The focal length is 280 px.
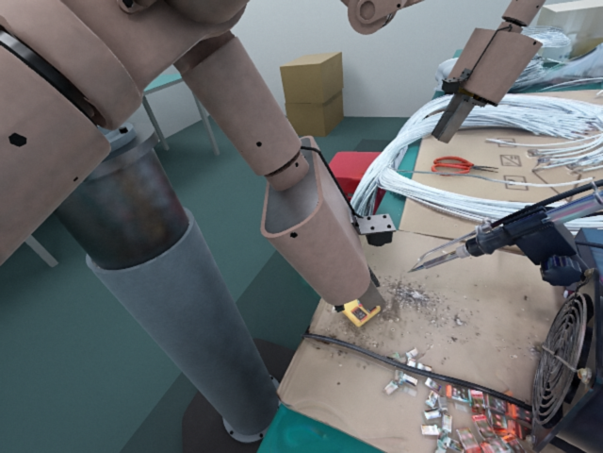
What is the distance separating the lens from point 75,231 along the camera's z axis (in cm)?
38.1

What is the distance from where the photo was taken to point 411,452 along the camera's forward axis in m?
0.25

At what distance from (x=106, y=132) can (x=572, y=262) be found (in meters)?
0.51

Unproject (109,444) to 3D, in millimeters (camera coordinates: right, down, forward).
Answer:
(-664, 755, 971)

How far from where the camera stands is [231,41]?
17.4 cm

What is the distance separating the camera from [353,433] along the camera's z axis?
0.27m

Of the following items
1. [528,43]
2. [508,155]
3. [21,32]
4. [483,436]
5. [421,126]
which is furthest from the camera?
[421,126]

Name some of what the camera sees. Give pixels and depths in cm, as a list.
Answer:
- black power cord [444,378]: 28.9 cm
- small rectangular block [527,413]: 26.0 cm

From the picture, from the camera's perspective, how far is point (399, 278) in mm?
402

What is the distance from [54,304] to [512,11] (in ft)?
7.13

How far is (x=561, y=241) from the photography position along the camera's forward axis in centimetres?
23.3

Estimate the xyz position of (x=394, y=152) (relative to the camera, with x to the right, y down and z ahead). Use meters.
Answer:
(0.239, -0.190, 0.722)

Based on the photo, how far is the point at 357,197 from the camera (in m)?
0.68

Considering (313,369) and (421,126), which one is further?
(421,126)

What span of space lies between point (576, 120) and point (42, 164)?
0.96 meters

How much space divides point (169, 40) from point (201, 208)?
82.70 inches

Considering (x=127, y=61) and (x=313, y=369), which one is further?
(x=313, y=369)

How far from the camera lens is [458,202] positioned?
488mm
